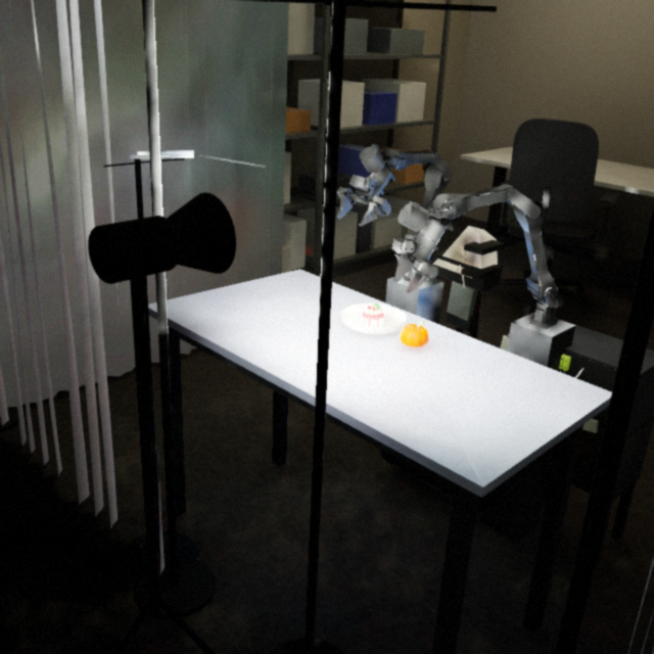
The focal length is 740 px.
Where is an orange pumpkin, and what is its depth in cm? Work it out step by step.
Pixel: (414, 338)
Endpoints: (399, 339), (428, 332)
Size in pixels = √((428 - 399)² + (339 - 332)²) = 30 px
Physical size ≈ 8.0 cm
Distance = focal length · physical size / size in pixels = 740 · 8.0 / 30 = 197.3 cm
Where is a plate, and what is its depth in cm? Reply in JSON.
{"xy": [399, 316], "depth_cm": 222.1}
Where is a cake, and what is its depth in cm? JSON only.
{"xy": [371, 314], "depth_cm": 214.5}
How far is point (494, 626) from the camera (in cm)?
211.6
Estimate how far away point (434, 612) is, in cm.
215.7
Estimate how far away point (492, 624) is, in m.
2.123
